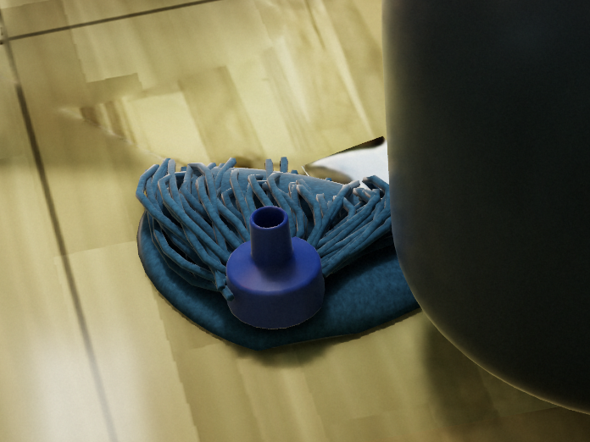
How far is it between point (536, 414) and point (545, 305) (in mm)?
166

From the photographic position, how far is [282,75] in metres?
1.818

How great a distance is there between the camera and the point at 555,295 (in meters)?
1.350

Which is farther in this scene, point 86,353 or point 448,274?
point 86,353

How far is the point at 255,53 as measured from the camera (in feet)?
6.048

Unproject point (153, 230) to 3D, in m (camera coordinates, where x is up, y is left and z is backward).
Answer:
(-0.007, 0.100, -1.651)

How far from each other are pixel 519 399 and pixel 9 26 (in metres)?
0.599

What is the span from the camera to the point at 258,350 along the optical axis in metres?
1.572

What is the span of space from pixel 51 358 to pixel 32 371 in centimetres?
1.7

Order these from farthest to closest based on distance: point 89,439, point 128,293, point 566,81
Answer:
point 128,293, point 89,439, point 566,81

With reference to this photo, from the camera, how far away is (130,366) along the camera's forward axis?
1.569 meters

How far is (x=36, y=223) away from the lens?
169.4cm

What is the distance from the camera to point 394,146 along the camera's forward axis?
1.431m

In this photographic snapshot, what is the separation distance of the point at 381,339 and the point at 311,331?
0.048 meters

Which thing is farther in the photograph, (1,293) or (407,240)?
(1,293)

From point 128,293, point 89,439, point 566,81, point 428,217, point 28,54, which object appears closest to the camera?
point 566,81

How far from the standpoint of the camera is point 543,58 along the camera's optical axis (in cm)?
127.3

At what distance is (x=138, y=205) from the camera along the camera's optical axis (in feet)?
5.588

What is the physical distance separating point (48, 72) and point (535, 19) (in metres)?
0.653

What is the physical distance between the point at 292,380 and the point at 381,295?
87mm

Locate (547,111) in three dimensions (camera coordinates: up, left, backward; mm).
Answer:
(60, -138, -1279)

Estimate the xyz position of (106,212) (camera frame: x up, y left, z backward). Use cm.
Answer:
(0.6, 13.7, -169.9)

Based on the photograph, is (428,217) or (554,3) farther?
(428,217)
